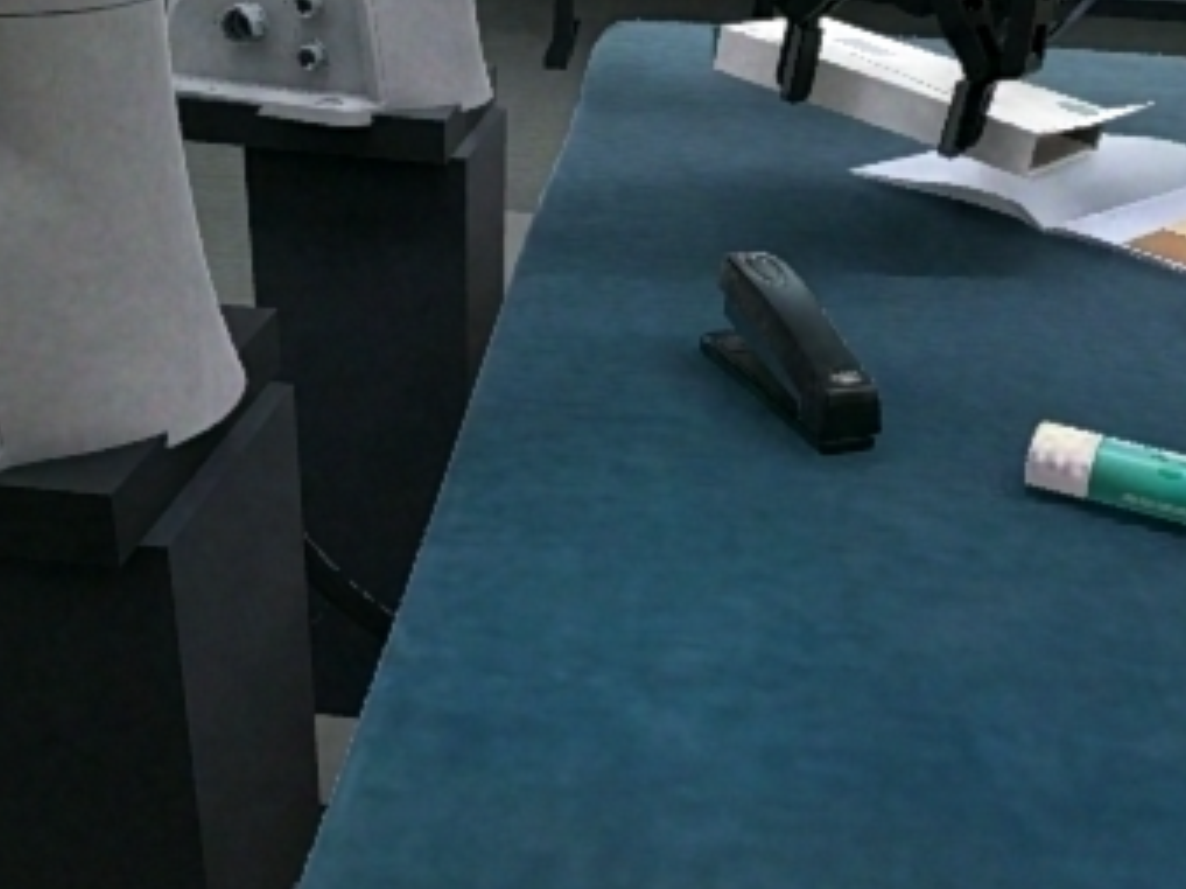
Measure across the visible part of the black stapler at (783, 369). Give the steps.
True span ≈ 4.6 cm
Edges: (756, 402), (829, 317)
Span in the image = √((829 − 756)² + (402 − 317)²) = 112 px
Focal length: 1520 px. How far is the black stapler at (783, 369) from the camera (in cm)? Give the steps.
Distance = focal length × true span ÷ span in the image = 1520 × 4.6 ÷ 112 = 62.4 cm
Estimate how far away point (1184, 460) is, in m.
0.55
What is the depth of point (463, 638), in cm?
46.1
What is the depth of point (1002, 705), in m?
0.45
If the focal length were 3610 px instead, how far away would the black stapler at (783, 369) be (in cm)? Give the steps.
Distance = focal length × true span ÷ span in the image = 3610 × 4.6 ÷ 112 = 148.3 cm
